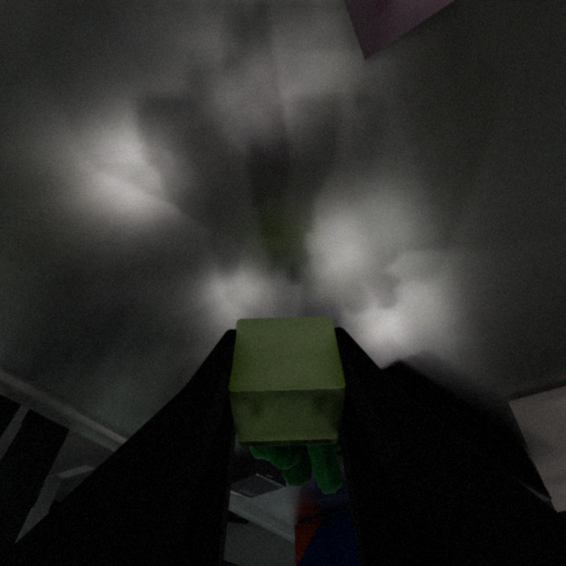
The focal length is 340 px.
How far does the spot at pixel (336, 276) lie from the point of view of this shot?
143 millimeters
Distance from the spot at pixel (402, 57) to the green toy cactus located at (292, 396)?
97 millimeters
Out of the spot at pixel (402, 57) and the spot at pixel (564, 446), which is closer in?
the spot at pixel (402, 57)
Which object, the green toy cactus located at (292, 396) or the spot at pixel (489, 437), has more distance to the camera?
the spot at pixel (489, 437)
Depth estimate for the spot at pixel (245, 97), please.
99 millimeters
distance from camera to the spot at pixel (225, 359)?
87 millimeters
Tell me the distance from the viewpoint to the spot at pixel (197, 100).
99 millimeters
